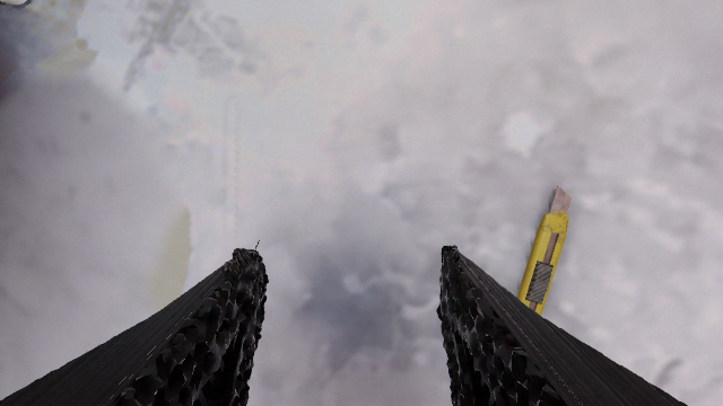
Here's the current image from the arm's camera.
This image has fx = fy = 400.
### Q: distance between the point at (471, 279) and the yellow utility knife located at (541, 259) in cm?
14.5 centimetres.

### depth from camera for the yellow utility knife located at (541, 259)
In cm, please.
20.6 centimetres.

### The point at (471, 279) vs the point at (167, 403): how much deeper into the scene is the first in cm?
2.5 centimetres.

